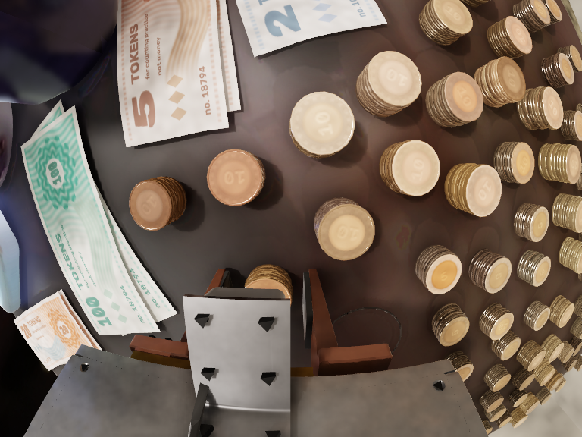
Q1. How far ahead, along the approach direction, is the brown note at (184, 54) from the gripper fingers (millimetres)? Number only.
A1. 22

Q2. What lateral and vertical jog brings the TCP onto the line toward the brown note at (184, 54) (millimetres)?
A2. 45 left, 134 up

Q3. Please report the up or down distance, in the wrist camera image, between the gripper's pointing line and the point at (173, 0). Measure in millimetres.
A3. 174 up

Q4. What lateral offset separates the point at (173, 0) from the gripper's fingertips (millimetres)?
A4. 57 left

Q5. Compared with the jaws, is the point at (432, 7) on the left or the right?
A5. right

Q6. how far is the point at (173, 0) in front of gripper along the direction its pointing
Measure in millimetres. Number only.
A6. 29

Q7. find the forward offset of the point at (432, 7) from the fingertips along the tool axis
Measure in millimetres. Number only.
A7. 15

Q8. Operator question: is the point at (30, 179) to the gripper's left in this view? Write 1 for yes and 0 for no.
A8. 1

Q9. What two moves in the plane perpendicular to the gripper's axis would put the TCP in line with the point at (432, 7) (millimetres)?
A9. 92 right, 166 up

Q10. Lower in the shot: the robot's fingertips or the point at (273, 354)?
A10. the point at (273, 354)

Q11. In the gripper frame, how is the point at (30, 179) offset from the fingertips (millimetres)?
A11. 189 left, 73 up, 11 forward

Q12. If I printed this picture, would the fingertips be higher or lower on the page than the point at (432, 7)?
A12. lower

